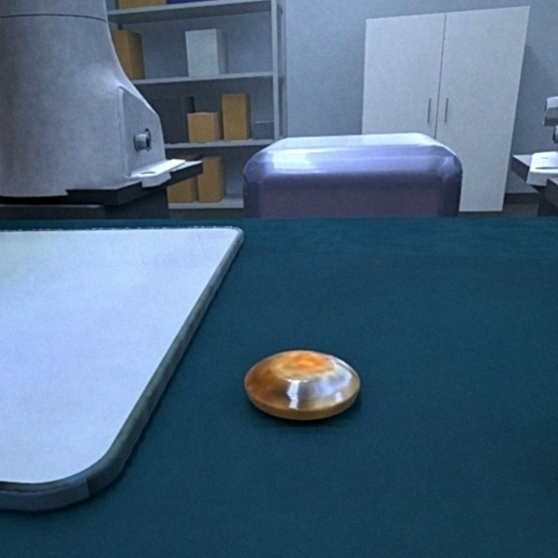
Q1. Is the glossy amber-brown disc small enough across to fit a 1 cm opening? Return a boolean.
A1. false

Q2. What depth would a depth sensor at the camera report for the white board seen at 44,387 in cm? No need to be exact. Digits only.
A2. 14

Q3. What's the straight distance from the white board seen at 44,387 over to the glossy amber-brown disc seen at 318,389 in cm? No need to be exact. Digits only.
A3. 7

